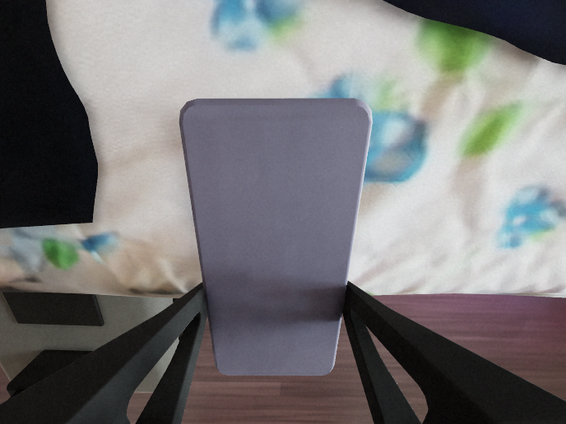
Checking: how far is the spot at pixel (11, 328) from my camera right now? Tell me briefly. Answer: Roughly 47.8 cm.
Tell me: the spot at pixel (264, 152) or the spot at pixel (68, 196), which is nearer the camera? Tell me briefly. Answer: That would be the spot at pixel (264, 152).
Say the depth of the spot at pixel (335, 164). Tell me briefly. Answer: Roughly 8.2 cm from the viewpoint.
